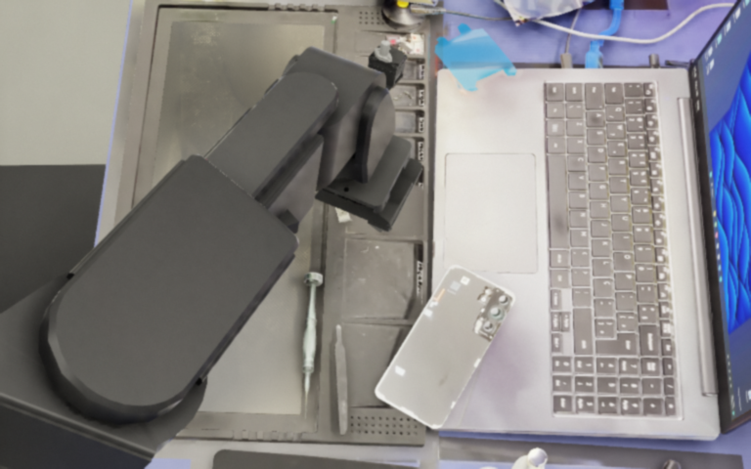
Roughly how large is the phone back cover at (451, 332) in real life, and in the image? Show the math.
Physical size ≈ 14.2 cm
Opposite edges: (405, 413), (484, 277)
Apparent size = √((484 - 405)² + (413 - 277)²) = 157 px
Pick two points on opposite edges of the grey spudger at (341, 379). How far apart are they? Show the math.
Physical size ≈ 9.8 cm
Opposite edges: (338, 325), (345, 434)
Apparent size = √((345 - 338)² + (434 - 325)²) = 109 px
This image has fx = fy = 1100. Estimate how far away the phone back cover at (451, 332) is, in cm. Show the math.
Distance from the camera = focal length · physical size / apparent size = 1100 · 14.2 / 157 = 99.5 cm
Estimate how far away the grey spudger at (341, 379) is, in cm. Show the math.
Distance from the camera = focal length · physical size / apparent size = 1100 · 9.8 / 109 = 98.9 cm
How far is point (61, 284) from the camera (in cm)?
55.4
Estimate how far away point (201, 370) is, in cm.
55.1
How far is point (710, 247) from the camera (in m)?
0.970
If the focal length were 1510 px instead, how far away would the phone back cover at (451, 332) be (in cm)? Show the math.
Distance from the camera = focal length · physical size / apparent size = 1510 · 14.2 / 157 = 136.6 cm
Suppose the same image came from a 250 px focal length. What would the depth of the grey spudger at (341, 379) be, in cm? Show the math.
Distance from the camera = focal length · physical size / apparent size = 250 · 9.8 / 109 = 22.5 cm
